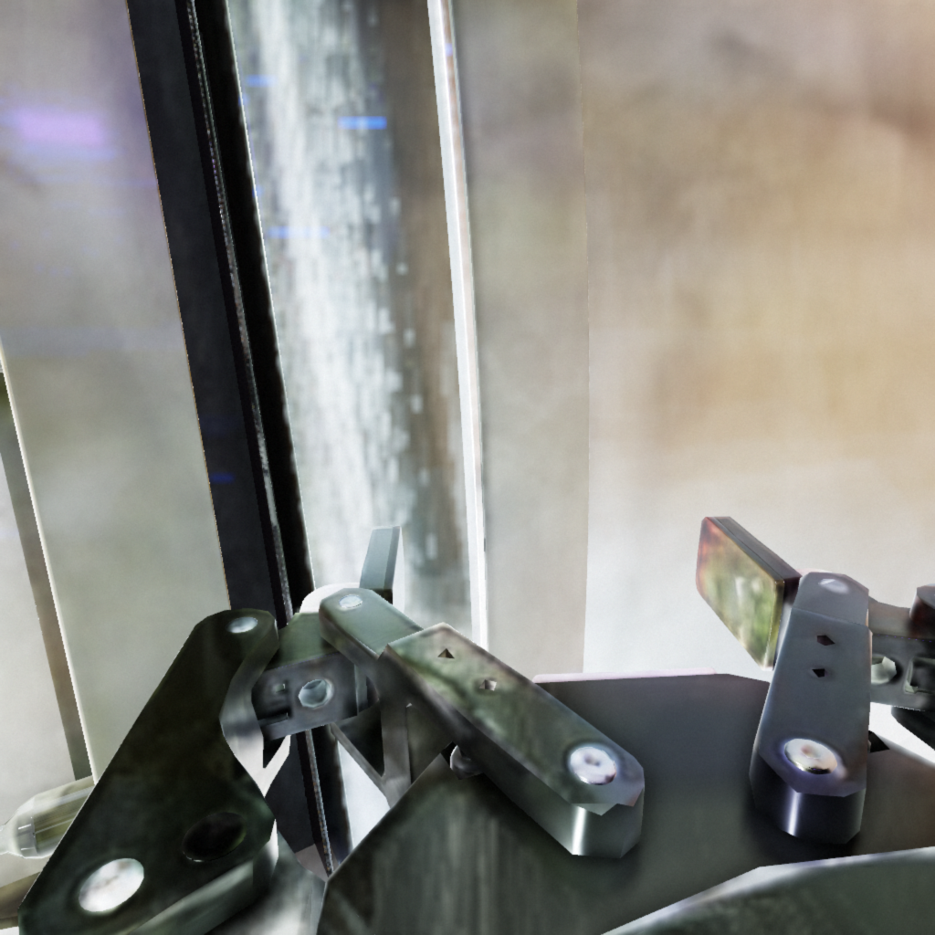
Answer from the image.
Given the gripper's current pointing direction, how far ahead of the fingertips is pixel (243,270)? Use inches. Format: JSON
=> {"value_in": 2.5}
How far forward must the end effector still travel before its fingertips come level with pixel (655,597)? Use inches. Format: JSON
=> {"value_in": 2.8}
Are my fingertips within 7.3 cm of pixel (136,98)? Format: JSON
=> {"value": false}
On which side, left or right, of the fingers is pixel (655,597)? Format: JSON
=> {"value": "right"}
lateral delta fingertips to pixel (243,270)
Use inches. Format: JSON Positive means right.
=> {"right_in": -3.7}
